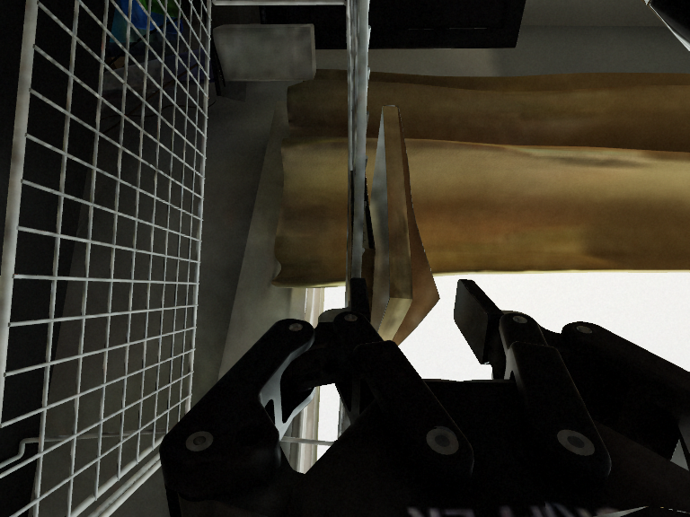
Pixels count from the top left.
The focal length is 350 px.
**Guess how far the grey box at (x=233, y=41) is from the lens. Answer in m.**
About 0.737 metres.

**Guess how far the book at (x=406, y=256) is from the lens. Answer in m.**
About 0.172 metres.

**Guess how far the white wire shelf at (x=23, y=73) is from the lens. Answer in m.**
About 0.202 metres.

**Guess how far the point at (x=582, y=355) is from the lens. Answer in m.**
About 0.112 metres.

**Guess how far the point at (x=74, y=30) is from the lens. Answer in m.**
About 0.237 metres.

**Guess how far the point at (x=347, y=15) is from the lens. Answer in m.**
About 0.474 metres.

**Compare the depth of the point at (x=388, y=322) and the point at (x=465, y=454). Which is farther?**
The point at (x=388, y=322).

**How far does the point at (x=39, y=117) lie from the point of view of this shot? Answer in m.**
About 0.427 metres.

